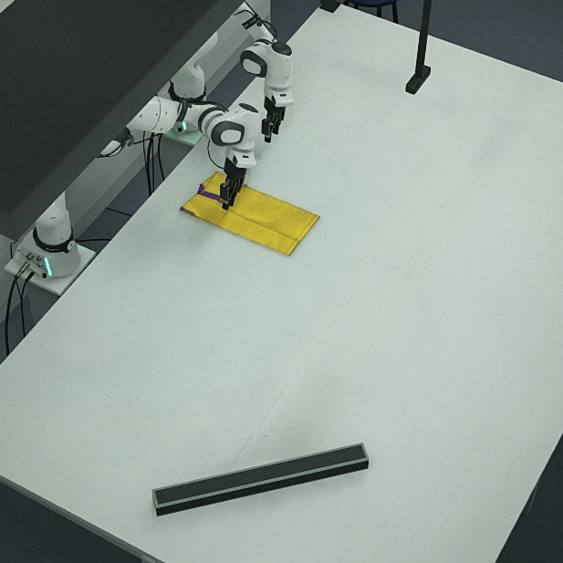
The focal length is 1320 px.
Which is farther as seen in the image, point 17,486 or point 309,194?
point 309,194

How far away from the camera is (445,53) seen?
16.359 feet

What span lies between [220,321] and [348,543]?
86.0cm

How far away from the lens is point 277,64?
432.3 centimetres

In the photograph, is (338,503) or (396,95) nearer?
(338,503)

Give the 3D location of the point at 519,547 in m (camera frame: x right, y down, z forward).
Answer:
(0.809, 0.905, 4.501)

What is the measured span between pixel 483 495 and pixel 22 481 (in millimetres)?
1313

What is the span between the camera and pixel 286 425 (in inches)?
153.96

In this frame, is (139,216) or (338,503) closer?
(338,503)

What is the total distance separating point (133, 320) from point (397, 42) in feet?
5.32

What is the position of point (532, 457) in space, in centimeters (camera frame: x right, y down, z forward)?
(72.9, 51.2, 385.1)

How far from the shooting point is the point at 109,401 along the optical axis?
3958mm

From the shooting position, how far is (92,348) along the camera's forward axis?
4083 mm

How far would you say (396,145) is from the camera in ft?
15.31

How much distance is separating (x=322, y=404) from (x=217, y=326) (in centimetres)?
43.6

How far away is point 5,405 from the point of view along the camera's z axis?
3.94 metres

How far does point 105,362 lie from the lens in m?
4.05
